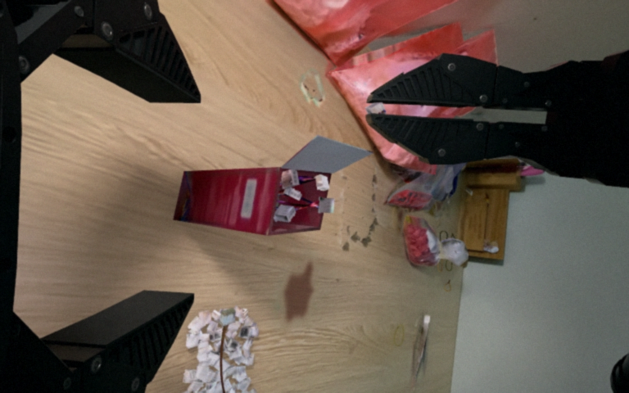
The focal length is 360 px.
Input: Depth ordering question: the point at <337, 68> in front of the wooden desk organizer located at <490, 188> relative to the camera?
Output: yep
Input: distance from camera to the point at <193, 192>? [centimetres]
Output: about 26.3 cm
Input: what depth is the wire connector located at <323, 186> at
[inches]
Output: about 8.9 in
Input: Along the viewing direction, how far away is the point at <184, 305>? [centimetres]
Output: about 17.4 cm
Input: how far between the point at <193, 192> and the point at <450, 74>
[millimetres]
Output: about 191 mm
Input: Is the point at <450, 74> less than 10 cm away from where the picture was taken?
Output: nope
